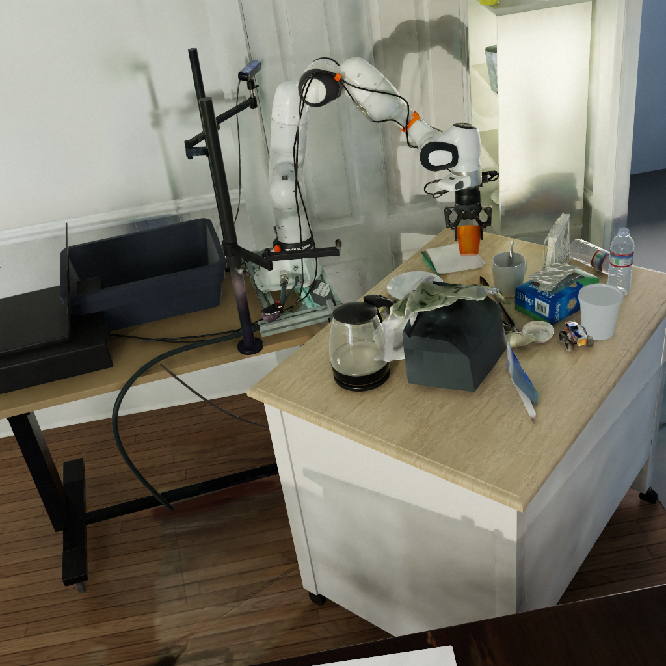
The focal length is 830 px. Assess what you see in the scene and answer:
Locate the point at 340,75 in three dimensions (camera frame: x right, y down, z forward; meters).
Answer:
(0.021, -0.712, 2.296)

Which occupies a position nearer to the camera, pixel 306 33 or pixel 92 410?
pixel 306 33

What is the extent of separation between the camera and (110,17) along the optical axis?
285.7 centimetres

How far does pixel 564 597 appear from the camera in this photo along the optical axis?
2609 mm

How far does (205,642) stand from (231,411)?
3.879 feet

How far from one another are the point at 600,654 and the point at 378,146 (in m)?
2.142

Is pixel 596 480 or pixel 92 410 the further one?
pixel 92 410

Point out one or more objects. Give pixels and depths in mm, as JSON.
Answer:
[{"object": "glass kettle", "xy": [356, 347], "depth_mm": 2083}, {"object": "orange cup", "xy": [468, 244], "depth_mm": 2517}, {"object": "white container", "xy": [602, 310], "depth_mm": 2148}, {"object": "white folded sheets", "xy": [451, 255], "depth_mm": 2670}, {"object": "green cloth", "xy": [431, 300], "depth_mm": 2044}]

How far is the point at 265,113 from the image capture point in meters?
3.099

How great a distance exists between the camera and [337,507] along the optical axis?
7.604 feet

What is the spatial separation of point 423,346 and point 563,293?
0.491 metres

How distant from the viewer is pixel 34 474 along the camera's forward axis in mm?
2834

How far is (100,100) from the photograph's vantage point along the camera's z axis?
118.11 inches

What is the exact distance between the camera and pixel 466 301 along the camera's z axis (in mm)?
2100

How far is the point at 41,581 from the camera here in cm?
295.1

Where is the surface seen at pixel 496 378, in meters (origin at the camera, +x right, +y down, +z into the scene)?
(0.420, 0.118, 2.131)

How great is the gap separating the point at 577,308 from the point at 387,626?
3.595ft
